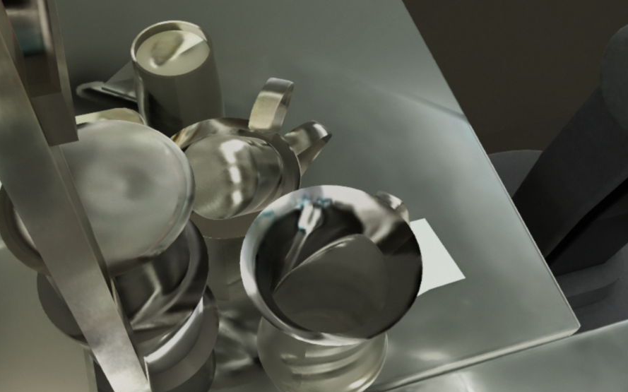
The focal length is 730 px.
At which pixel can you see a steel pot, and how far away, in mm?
(364,272), 633 mm

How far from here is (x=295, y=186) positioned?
0.67 meters

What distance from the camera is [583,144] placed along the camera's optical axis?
101.6 centimetres

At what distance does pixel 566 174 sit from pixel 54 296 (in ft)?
2.60

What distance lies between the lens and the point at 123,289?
1.512 feet

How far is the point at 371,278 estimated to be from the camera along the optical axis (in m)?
0.63

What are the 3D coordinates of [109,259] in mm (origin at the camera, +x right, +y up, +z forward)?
(-121, -38, 433)

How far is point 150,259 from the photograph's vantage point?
1.419 feet

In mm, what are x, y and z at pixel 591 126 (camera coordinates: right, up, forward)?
(377, 95, 988)

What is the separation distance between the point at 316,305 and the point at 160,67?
29.4 cm

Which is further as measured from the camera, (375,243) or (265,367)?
(265,367)

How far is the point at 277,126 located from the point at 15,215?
0.30m

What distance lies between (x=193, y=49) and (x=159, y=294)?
0.36 meters

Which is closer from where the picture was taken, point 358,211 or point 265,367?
point 358,211

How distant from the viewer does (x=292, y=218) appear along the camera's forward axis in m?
0.59

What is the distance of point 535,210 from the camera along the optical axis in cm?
119.0

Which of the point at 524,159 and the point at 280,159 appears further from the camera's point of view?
the point at 524,159

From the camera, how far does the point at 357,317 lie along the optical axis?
71.9 centimetres
